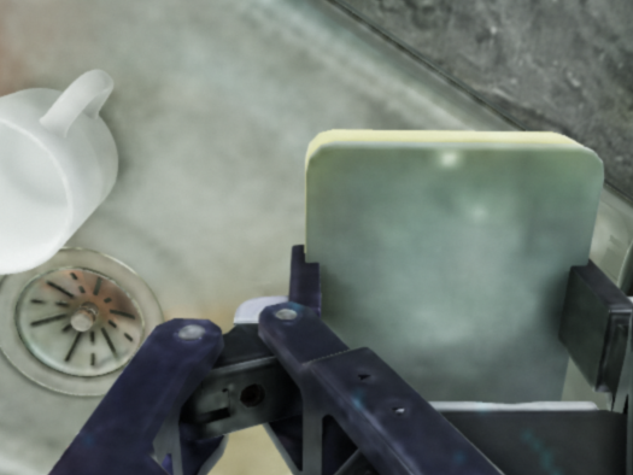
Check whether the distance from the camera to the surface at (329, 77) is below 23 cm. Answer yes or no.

no

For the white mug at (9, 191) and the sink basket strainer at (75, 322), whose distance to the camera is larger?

sink basket strainer

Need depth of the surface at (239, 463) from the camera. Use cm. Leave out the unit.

44.5

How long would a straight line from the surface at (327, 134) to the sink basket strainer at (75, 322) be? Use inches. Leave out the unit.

12.9

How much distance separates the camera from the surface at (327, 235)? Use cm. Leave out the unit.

14.7

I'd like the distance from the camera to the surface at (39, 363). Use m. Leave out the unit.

0.428

